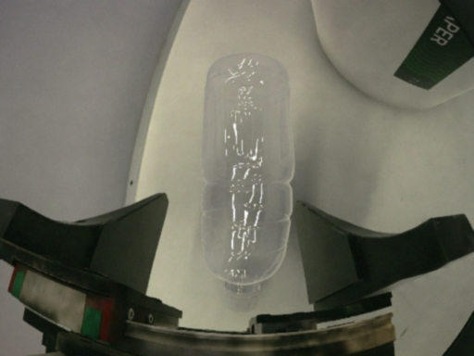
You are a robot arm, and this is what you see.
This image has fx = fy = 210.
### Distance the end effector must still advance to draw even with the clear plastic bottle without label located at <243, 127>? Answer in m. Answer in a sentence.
It's 0.022 m.

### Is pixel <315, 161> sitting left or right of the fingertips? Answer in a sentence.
For pixel <315, 161>, it's right.

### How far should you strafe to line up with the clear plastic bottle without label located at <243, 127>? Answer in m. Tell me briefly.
Just about 0.008 m to the right.

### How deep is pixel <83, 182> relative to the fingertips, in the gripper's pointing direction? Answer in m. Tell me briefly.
Still 0.041 m.

